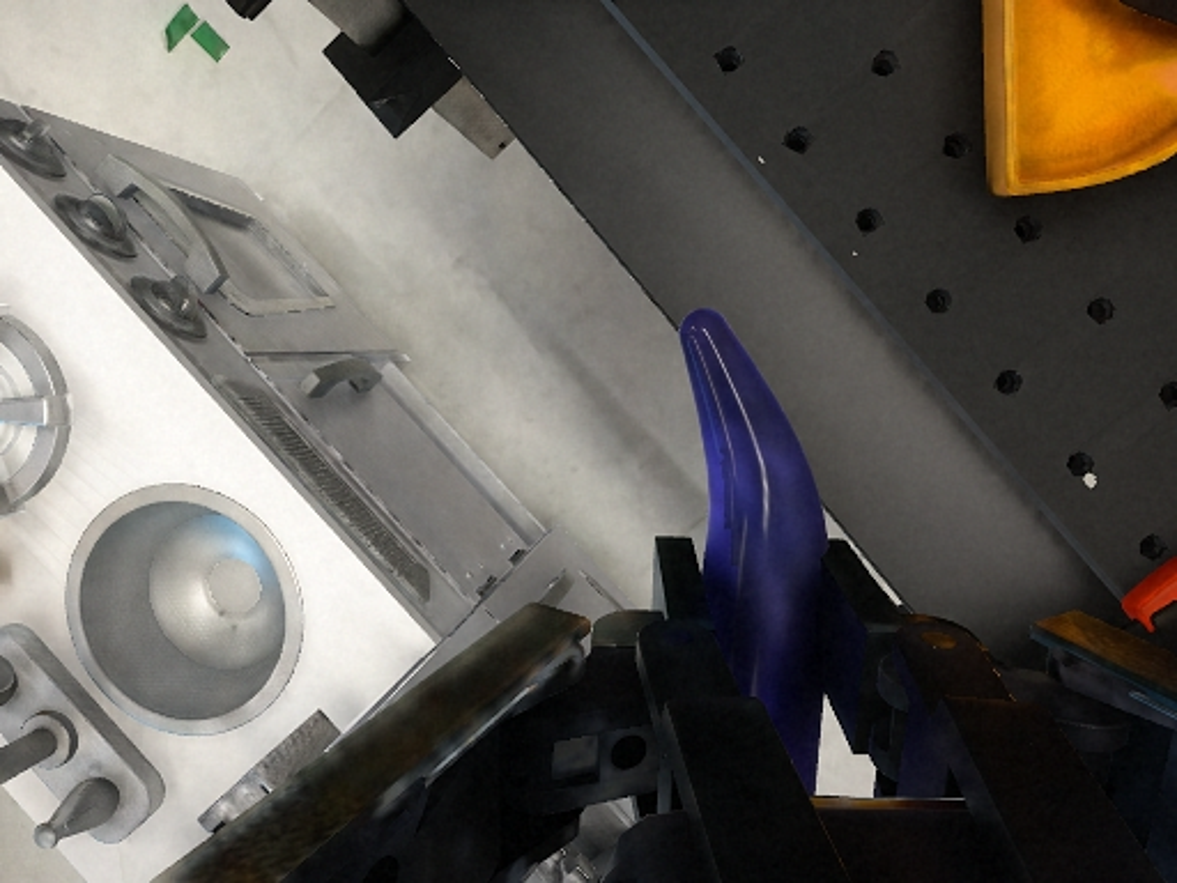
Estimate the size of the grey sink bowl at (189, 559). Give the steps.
True size ≈ 16.3 cm
Opposite edges: (94, 518), (275, 699)
Size in pixels = sqrt((275 - 94)^2 + (699 - 518)^2) = 256 px
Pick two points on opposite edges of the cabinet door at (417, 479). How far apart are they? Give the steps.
True size ≈ 21.7 cm
Opposite edges: (316, 368), (503, 574)
Size in pixels = sqrt((503 - 316)^2 + (574 - 368)^2) = 278 px
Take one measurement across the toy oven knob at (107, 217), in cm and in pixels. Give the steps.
True size ≈ 3.5 cm
Opposite edges: (87, 197), (126, 236)
Size in pixels = sqrt((126 - 87)^2 + (236 - 197)^2) = 55 px
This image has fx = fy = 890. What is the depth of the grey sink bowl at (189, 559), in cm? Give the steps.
Distance = focal length * true size / size in pixels = 890 * 16.3 / 256 = 56.7 cm
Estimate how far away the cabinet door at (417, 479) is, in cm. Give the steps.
Distance = focal length * true size / size in pixels = 890 * 21.7 / 278 = 69.5 cm
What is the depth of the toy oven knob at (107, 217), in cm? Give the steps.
Distance = focal length * true size / size in pixels = 890 * 3.5 / 55 = 56.6 cm
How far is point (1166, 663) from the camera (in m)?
0.113
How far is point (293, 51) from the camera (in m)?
0.975
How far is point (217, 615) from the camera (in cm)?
62.7
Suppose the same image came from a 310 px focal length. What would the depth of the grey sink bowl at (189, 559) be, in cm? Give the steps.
Distance = focal length * true size / size in pixels = 310 * 16.3 / 256 = 19.7 cm
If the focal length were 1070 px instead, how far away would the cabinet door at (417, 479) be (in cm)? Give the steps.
Distance = focal length * true size / size in pixels = 1070 * 21.7 / 278 = 83.5 cm
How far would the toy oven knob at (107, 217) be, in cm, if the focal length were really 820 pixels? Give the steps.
Distance = focal length * true size / size in pixels = 820 * 3.5 / 55 = 52.2 cm
